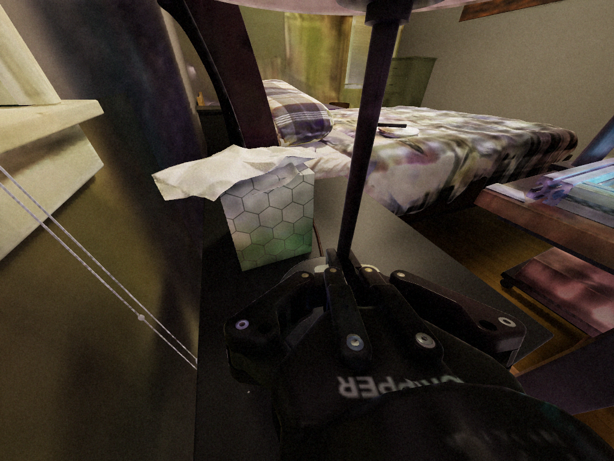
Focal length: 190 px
Query: How much do I need to move up or down, in my own frame, to center the gripper on the crumpled tissue @ (x=214, y=170)?
A) up: 7.4 centimetres
B) down: 7.4 centimetres
Result: A)
Query: how to center the jaws on the patterned tissue box @ (x=262, y=225)? left or right, up or down, how much
A) right: 8.1 centimetres / up: 0.8 centimetres
B) left: 8.1 centimetres / up: 0.8 centimetres
Result: B)
Query: Report the distance the crumpled tissue @ (x=214, y=170) lies ahead of the fingertips along the gripper's heading.
A) 4.9 centimetres
B) 9.7 centimetres
C) 2.5 centimetres
Result: A)
Query: I need to line up with the crumpled tissue @ (x=214, y=170). How far sideways?
A) right: 11.9 centimetres
B) left: 11.9 centimetres
Result: B)
Query: How far must the end effector move forward until its tips are level with the patterned tissue box @ (x=262, y=225)?
A) 7.7 centimetres
B) 13.4 centimetres
C) 4.4 centimetres
D) 2.5 centimetres
Result: A)
